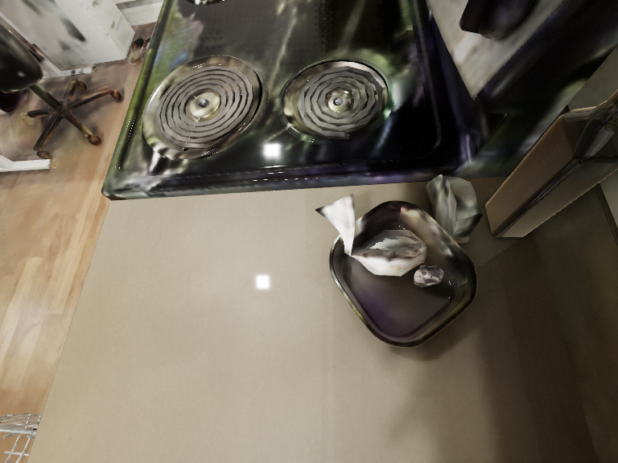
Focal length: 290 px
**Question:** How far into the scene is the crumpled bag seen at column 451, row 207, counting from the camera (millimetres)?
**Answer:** 335 millimeters

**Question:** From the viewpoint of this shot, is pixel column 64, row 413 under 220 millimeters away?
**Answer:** no

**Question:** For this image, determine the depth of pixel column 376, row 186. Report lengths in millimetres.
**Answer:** 421 millimeters

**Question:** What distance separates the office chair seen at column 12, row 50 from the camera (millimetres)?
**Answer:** 1361 millimeters

